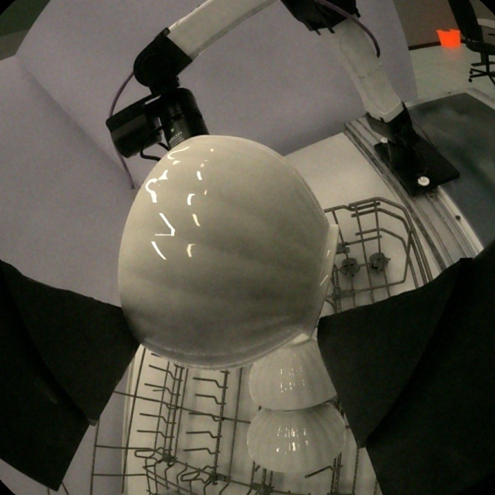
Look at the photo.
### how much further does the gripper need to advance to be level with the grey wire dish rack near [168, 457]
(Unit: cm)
5.1 centimetres

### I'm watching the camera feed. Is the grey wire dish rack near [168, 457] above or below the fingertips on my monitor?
below

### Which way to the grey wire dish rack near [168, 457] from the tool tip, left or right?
left

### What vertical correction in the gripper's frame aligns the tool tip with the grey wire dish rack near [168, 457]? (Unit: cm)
38.7 centimetres down

